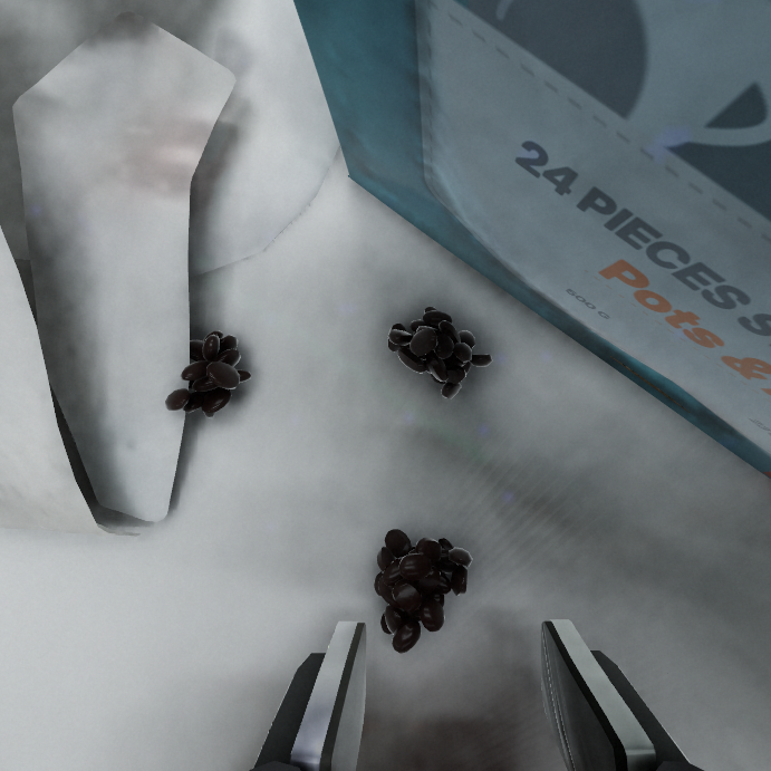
The in-plane displacement between the gripper axis and the point at (188,469) amounts to 0.09 m left and 0.04 m up.
To line the gripper up with the point at (200,23), it should move 0.09 m left and 0.20 m up.
With respect to the fingers, the point at (205,447) is located on the left.
Aiming the end effector at the point at (205,447) requires, in the camera image, a move up.
